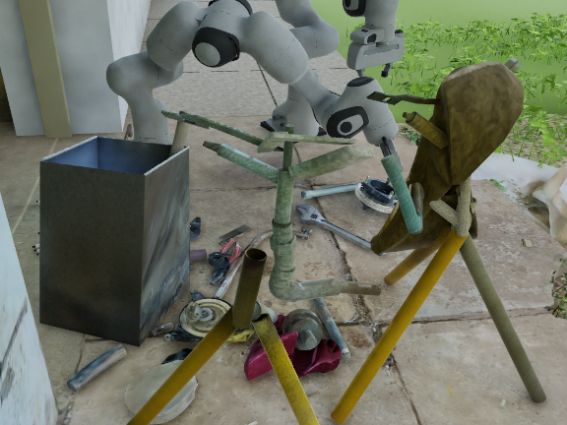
Would you mind estimating how wide the metal box bin is? Use a full sentence. The estimated width of the metal box bin is 317 mm.
Which is the more distant of the red handled pliers at pixel (218, 277) and the brown cover? Use a full sentence. As for the red handled pliers at pixel (218, 277) and the brown cover, the farther away is the red handled pliers.
If you stretched a string from the metal box bin at pixel (136, 231) straight to the red handled pliers at pixel (218, 277), how long would it be? Use a full sentence. As the crow flies, the metal box bin at pixel (136, 231) to the red handled pliers at pixel (218, 277) is 340 mm.
